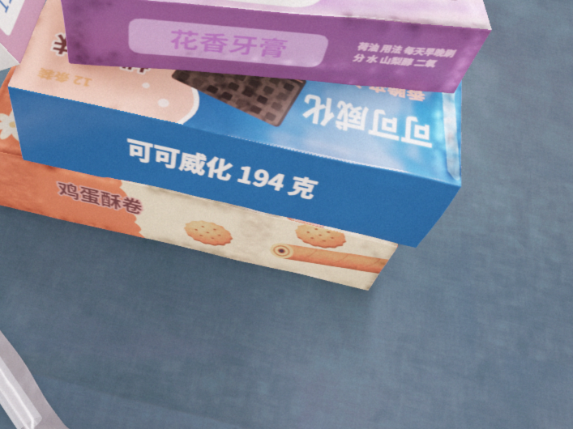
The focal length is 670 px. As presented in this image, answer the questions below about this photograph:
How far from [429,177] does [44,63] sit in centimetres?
18.3

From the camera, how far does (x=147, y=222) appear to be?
369 millimetres

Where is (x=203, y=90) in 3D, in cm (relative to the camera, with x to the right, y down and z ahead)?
(-3.8, -5.8, 31.3)

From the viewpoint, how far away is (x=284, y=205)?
0.340 m

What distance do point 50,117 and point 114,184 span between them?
52 mm

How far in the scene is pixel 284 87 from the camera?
0.324 metres

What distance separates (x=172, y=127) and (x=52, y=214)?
117 mm

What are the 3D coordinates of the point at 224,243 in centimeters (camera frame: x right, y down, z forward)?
(-3.5, 1.6, 37.5)

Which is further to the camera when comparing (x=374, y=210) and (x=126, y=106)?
(x=374, y=210)

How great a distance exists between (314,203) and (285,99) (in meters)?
0.053

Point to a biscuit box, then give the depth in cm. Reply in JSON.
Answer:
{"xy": [255, 236], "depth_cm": 36.5}

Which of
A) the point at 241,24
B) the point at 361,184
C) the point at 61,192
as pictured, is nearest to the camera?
the point at 241,24

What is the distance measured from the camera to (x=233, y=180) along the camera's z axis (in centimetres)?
32.9

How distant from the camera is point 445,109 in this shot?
0.336m

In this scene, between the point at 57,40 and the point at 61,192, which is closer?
the point at 57,40

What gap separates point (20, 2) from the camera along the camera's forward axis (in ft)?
0.999

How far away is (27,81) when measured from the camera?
0.971 feet

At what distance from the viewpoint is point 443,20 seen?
307mm
